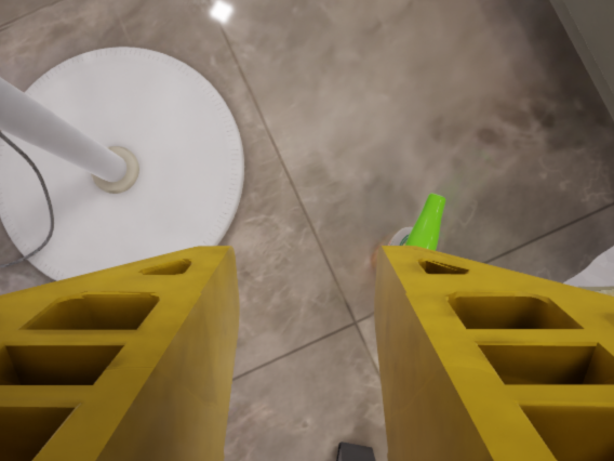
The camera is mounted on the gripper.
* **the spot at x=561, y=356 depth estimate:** 6 centimetres
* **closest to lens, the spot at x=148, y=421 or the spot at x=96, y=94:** the spot at x=148, y=421
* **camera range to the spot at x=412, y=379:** 7 centimetres
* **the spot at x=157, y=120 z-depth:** 89 centimetres
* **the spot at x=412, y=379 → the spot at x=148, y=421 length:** 3 centimetres
